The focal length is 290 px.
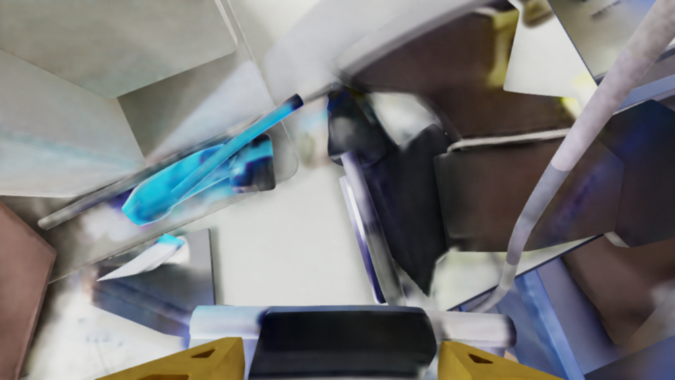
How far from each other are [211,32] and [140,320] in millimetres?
163

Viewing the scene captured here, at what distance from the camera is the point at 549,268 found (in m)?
0.439

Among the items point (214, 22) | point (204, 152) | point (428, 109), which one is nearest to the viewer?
point (214, 22)

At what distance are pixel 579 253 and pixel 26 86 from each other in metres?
0.580

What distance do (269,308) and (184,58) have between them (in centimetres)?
14.0

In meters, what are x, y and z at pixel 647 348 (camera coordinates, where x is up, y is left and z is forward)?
(-0.228, -0.447, 0.421)

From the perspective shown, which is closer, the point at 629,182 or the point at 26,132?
the point at 26,132

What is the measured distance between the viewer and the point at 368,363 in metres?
0.089

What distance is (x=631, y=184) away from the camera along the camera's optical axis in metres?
0.181

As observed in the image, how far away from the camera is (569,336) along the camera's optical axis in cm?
42.4

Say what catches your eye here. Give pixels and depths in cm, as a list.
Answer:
- bright blue utensil (164, 192): 15.7 cm
- white cable (653, 27): 5.1 cm
- white paper slip (151, 257): 17.0 cm

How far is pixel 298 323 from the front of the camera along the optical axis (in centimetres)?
8.9

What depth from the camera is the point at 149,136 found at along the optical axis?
6.96 inches

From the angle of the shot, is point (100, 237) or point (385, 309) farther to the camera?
point (100, 237)

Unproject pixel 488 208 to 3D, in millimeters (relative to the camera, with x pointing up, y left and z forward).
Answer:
(-11, -88, 170)

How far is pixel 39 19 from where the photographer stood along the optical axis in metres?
0.103

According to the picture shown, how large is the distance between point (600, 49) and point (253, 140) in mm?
496

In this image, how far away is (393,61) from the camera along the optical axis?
0.174 metres
